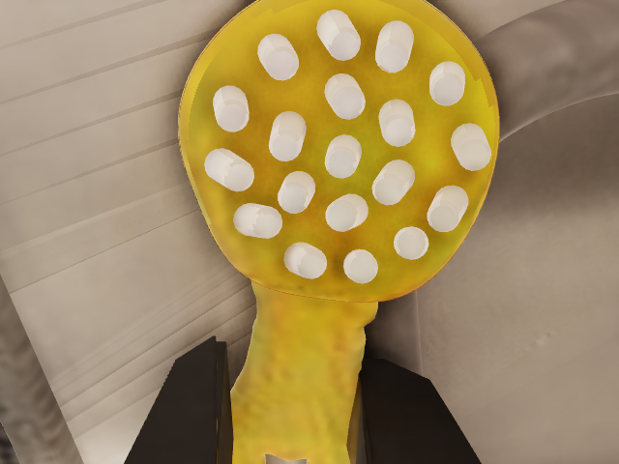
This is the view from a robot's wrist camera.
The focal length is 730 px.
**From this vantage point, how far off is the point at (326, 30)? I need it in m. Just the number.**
0.079

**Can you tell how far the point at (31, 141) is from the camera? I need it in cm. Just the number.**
9.8

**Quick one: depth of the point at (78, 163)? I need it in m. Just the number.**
0.101

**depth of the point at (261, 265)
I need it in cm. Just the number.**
9.3

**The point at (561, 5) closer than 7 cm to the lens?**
no

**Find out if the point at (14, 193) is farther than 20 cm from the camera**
no

